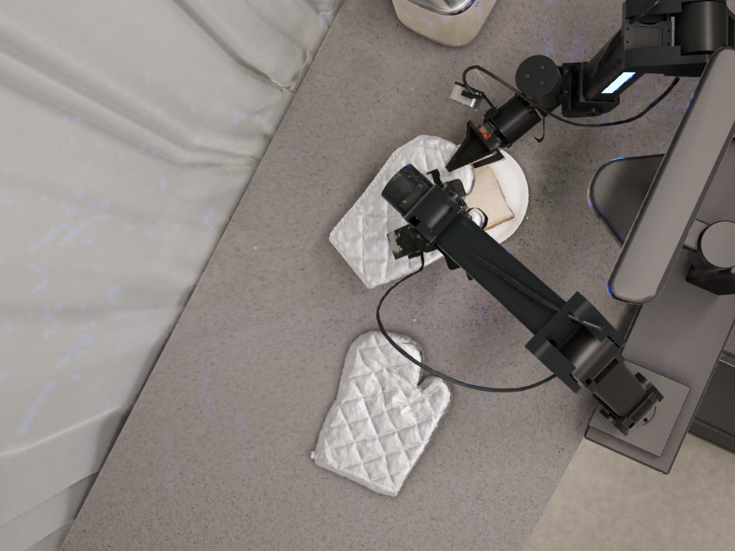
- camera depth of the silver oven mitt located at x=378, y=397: 1.46 m
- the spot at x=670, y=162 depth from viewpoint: 0.88 m
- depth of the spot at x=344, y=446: 1.47 m
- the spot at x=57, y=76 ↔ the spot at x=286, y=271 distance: 0.67 m
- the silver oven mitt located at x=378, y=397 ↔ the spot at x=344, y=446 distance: 0.11 m
